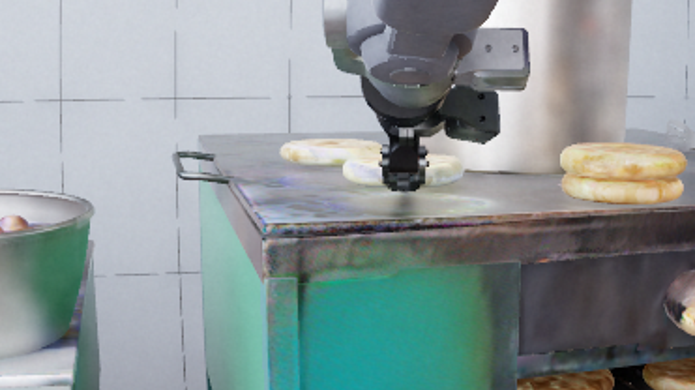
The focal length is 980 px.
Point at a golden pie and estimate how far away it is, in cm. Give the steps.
Position in the image: (609, 162)
Edges: (560, 161), (687, 161)
Span in pixels = 687 - 560 = 127 px
Physical span ≈ 11.8 cm
Depth = focal length * physical span / span in pixels = 980 * 11.8 / 127 = 91.1 cm
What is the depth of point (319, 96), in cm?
252.4
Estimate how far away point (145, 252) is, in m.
2.408
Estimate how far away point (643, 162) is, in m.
0.860
